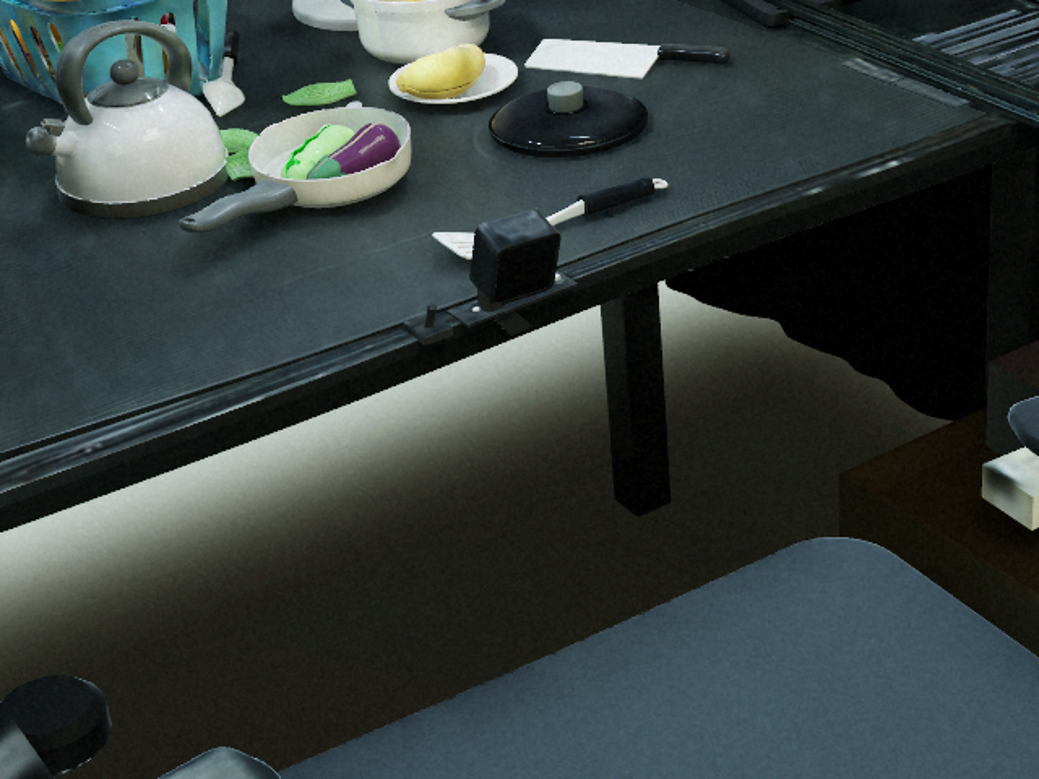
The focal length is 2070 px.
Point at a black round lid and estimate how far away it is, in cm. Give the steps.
Location: (547, 119)
Edges: (490, 119), (647, 119)
Span in the image = 647 - 490 = 157 px
Real span: about 11.7 cm
Depth = focal length * real span / span in the image = 2070 * 11.7 / 157 = 154.3 cm
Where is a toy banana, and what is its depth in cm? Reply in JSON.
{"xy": [453, 70], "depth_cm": 156.0}
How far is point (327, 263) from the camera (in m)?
1.366
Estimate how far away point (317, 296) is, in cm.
132.6
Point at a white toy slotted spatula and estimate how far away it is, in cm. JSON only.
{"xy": [643, 187], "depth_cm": 140.3}
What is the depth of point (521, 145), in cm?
149.0
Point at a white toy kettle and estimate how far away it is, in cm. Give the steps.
Location: (142, 140)
Edges: (82, 32), (152, 215)
Span in the image = sqrt((152 - 82)^2 + (215 - 32)^2) = 196 px
Real span: about 13.5 cm
Depth = focal length * real span / span in the image = 2070 * 13.5 / 196 = 142.6 cm
